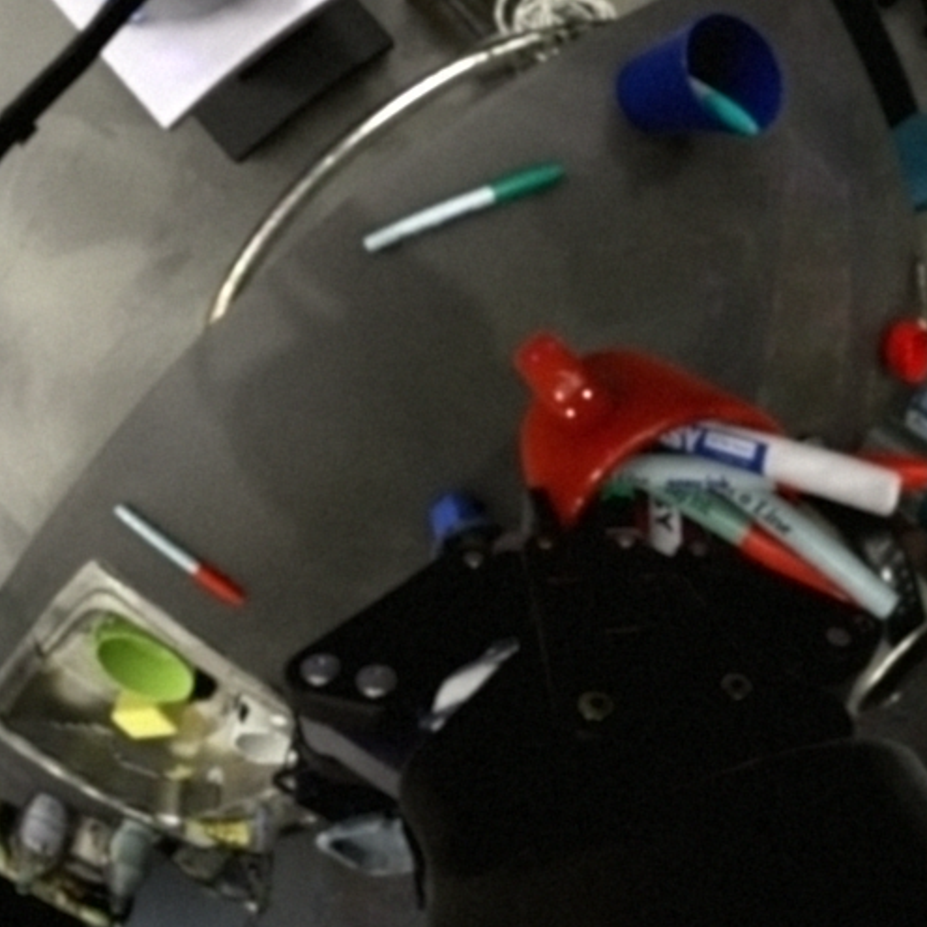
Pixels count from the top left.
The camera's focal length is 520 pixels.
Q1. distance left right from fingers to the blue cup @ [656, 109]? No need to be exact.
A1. Right 4 inches

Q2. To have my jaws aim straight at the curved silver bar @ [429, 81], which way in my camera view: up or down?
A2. Up

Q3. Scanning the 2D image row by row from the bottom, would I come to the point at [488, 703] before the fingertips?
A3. Yep

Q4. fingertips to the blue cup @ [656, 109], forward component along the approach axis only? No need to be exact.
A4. 6 inches

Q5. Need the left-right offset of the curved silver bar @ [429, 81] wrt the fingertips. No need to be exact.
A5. Left 2 inches

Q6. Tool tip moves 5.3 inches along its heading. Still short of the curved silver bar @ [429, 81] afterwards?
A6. Yep

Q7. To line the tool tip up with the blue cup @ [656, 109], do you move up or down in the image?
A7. Up

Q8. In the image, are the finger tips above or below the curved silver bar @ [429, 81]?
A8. Below

